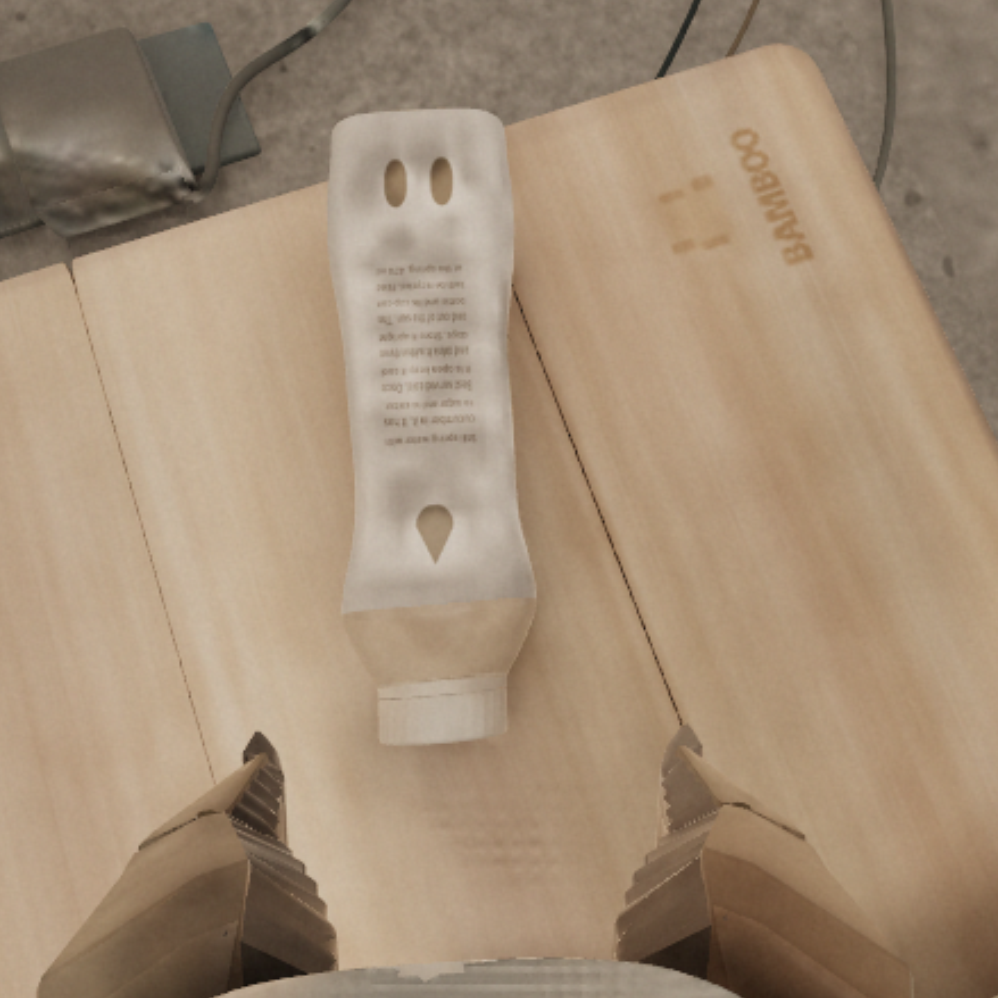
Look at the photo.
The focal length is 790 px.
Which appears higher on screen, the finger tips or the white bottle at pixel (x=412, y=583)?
the white bottle at pixel (x=412, y=583)

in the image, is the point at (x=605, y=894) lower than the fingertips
yes

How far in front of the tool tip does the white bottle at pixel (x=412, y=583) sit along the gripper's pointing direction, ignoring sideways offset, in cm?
5 centimetres

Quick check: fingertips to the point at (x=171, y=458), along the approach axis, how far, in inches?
5 inches

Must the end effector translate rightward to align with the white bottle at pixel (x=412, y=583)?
no

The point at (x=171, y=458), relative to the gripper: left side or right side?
left

